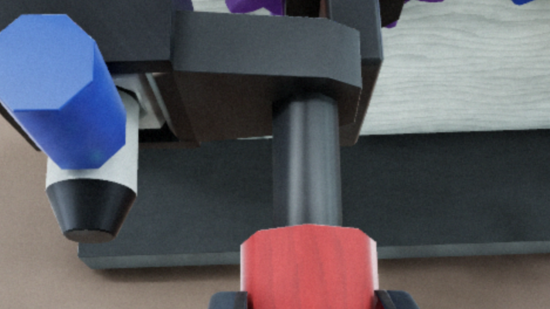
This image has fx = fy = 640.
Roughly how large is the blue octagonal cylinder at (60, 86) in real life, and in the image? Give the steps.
Actual size: about 2.6 cm
Edges: (8, 25), (116, 152)
Apparent size = sqrt((116 - 8)^2 + (152 - 25)^2) = 167 px
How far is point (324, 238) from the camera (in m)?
0.102
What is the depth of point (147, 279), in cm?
27.7
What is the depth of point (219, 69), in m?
0.107
